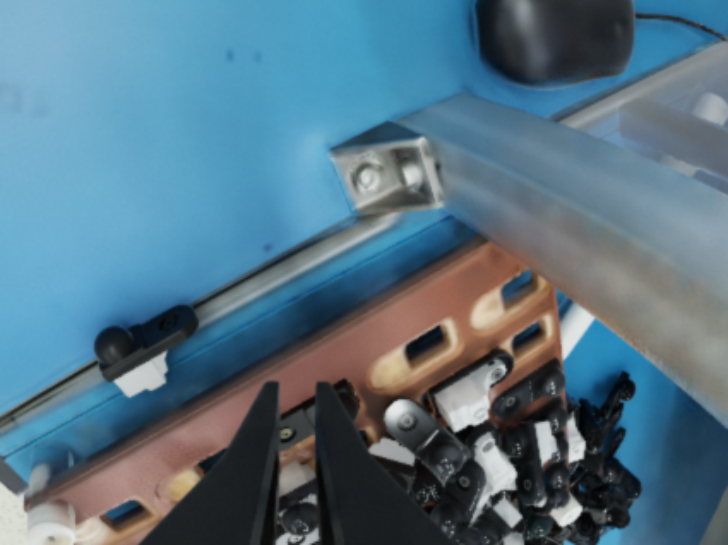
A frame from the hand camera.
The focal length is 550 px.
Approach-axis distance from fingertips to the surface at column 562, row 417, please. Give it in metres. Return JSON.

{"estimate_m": 0.14}

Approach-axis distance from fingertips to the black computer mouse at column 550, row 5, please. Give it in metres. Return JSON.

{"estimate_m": 0.17}

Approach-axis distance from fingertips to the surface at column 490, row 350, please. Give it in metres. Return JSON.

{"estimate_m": 0.14}

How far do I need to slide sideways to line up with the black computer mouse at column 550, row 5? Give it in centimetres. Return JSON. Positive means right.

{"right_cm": 12}

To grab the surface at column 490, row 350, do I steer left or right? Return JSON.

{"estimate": "right"}

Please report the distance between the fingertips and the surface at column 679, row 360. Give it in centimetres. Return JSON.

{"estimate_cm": 11}

